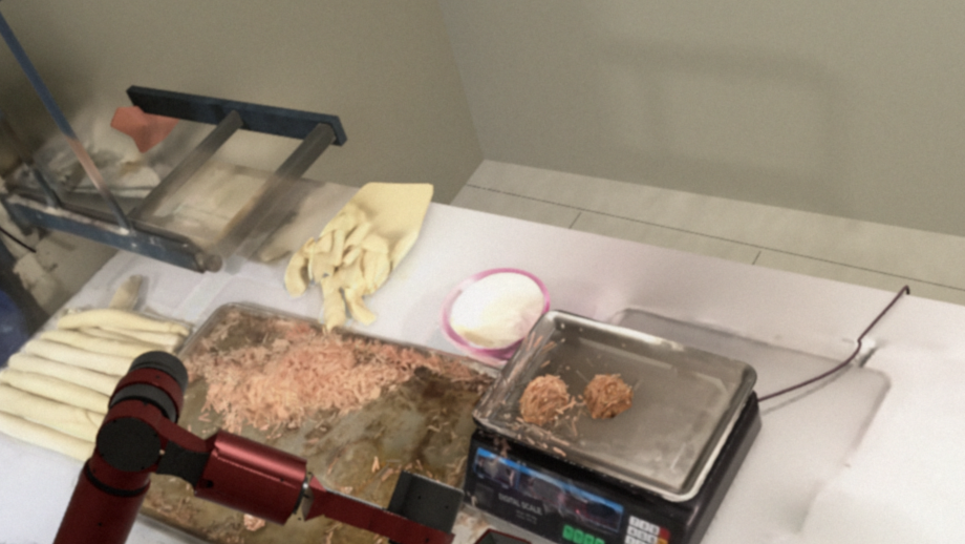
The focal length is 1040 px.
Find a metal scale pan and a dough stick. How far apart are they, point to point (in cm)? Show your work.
Metal scale pan: at (668, 443), depth ~ 136.5 cm
Dough stick: at (61, 417), depth ~ 179.5 cm
Gap in the image plane ~ 94.9 cm
Depth gap = 179.5 - 136.5 = 43.0 cm
Distance = sqrt(gap in the image plane**2 + depth gap**2) = sqrt(94.9**2 + 43.0**2) = 104.2 cm
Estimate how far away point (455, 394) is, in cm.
166.2
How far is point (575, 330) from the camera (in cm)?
154.4
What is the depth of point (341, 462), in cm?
162.5
